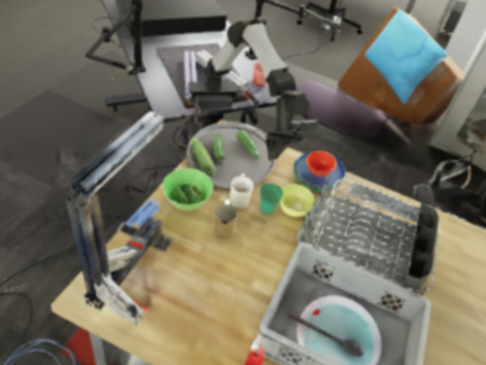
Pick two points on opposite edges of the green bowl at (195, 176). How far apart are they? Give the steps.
True size ≈ 15.7 cm
Opposite edges: (162, 189), (212, 189)
Size in pixels = 212 - 162 = 50 px
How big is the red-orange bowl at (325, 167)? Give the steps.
True size ≈ 10.5 cm
Opposite edges: (307, 164), (335, 164)
Size in pixels = 335 - 307 = 28 px
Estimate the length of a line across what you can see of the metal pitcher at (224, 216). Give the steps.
True size ≈ 12.1 cm
Opposite edges: (221, 238), (228, 199)
Size in pixels = √((228 - 221)² + (238 - 199)²) = 40 px
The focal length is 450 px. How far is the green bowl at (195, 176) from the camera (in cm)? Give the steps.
Distance from the camera = focal length · true size / size in pixels = 450 · 15.7 / 50 = 141.3 cm
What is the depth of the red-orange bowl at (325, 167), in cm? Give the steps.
Distance from the camera = focal length · true size / size in pixels = 450 · 10.5 / 28 = 168.8 cm
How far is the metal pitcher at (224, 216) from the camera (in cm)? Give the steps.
Distance from the camera = focal length · true size / size in pixels = 450 · 12.1 / 40 = 136.1 cm
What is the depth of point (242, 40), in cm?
152.3
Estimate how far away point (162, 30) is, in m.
2.189
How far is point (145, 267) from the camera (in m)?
1.274
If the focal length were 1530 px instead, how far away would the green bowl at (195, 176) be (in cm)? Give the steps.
Distance from the camera = focal length · true size / size in pixels = 1530 · 15.7 / 50 = 480.4 cm
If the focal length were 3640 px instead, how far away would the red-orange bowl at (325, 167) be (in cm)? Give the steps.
Distance from the camera = focal length · true size / size in pixels = 3640 · 10.5 / 28 = 1365.0 cm
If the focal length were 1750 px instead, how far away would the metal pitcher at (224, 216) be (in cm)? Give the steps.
Distance from the camera = focal length · true size / size in pixels = 1750 · 12.1 / 40 = 529.4 cm
